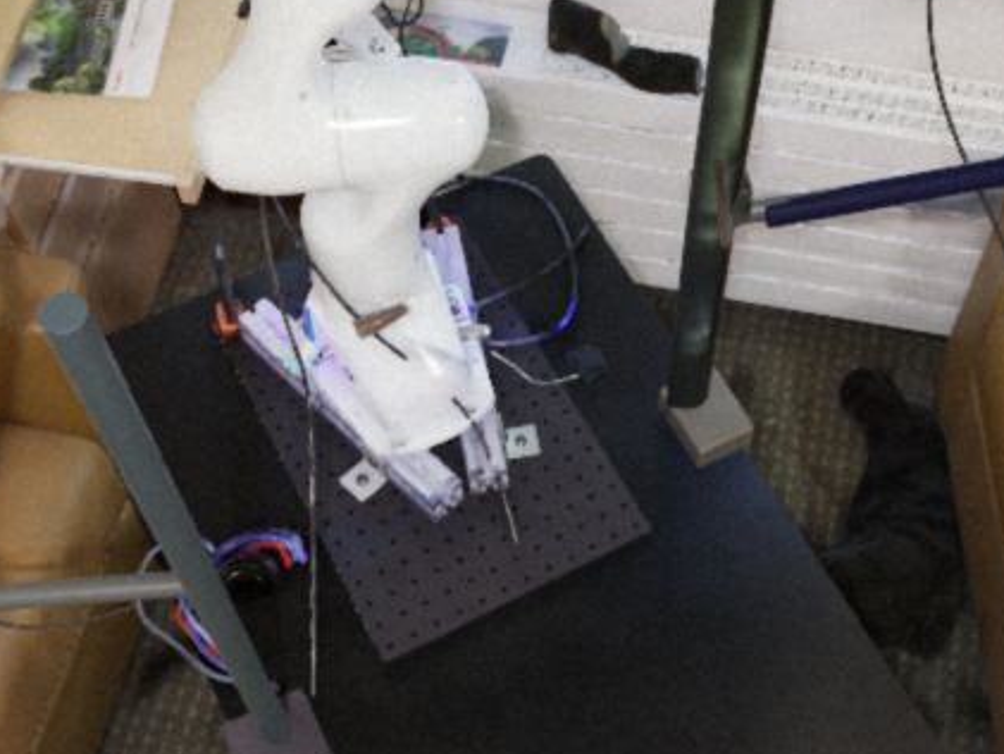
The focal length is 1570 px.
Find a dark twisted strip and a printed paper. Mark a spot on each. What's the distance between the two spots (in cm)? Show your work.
Dark twisted strip: at (595, 32), depth ≈ 207.0 cm
Printed paper: at (106, 27), depth ≈ 202.6 cm
Gap across the image ≈ 63.2 cm
Depth gap = 207.0 - 202.6 = 4.4 cm
Total distance = sqrt(gap across the image^2 + depth gap^2) = sqrt(63.2^2 + 4.4^2) = 63.4 cm
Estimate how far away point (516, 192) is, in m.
1.85
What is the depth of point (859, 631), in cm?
157.9
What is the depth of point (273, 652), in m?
1.56
